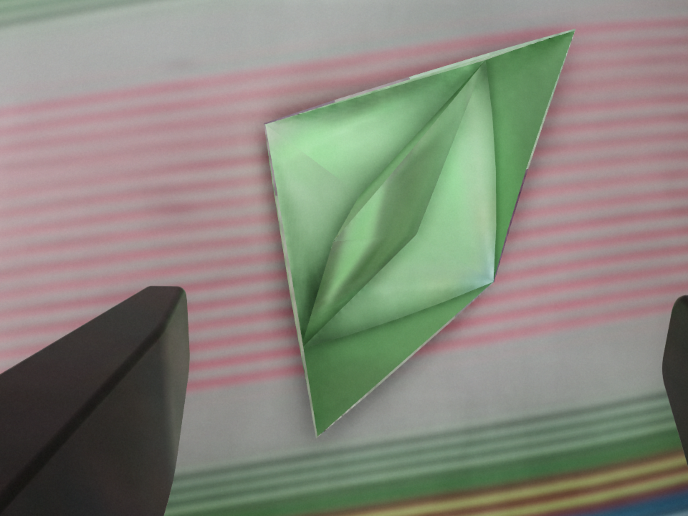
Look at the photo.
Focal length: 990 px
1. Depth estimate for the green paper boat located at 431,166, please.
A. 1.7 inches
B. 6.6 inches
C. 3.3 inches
B
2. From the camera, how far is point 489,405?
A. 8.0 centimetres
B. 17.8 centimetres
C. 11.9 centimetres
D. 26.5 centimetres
B
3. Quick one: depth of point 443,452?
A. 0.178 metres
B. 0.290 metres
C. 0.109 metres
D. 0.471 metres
A
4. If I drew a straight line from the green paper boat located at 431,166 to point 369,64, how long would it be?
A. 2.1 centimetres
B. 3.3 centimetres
A
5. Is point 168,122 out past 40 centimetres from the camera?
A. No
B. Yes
A
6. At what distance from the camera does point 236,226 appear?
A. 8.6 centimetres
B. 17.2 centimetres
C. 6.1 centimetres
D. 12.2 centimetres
B
